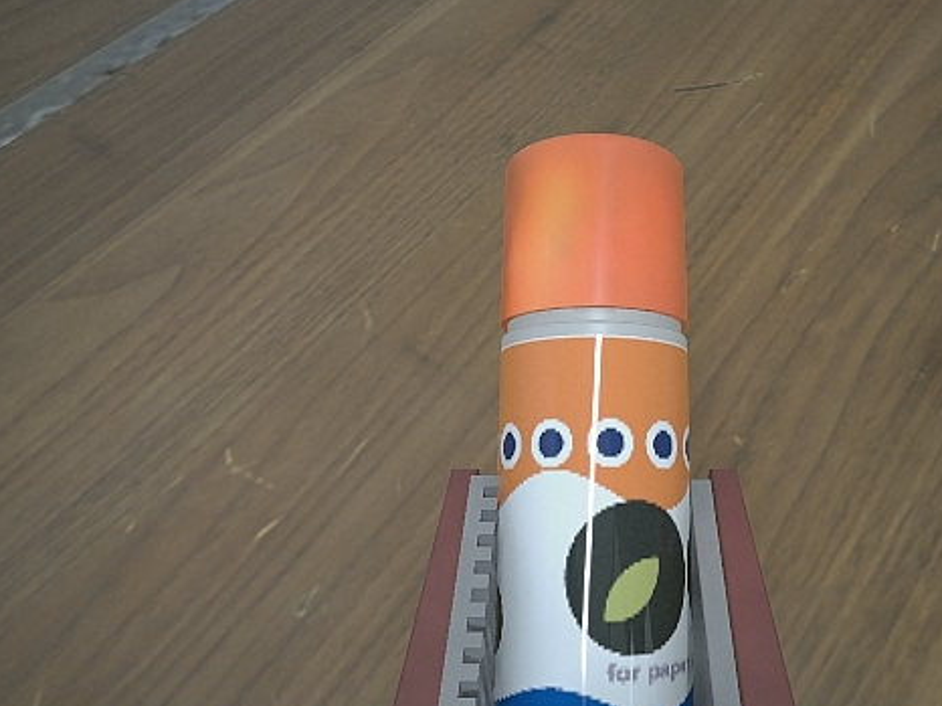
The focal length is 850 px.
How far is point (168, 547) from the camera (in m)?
0.224
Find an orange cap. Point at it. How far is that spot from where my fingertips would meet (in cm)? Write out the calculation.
Where the fingertips would meet: pixel (594, 516), depth ≈ 12.5 cm
Orange cap: pixel (575, 225), depth ≈ 11.3 cm
Ahead = object depth − fingertip depth = 11.3 − 12.5 = -1.2 cm
Right of the fingertips ≈ -0.3 cm
Down from the fingertips ≈ -4.1 cm
Straight-line distance = √(ahead² + right² + down²) = √((-1.2)² + (-0.3)² + (-4.1)²) = 4.3 cm
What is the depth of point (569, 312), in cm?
11.2
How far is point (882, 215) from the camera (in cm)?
30.0
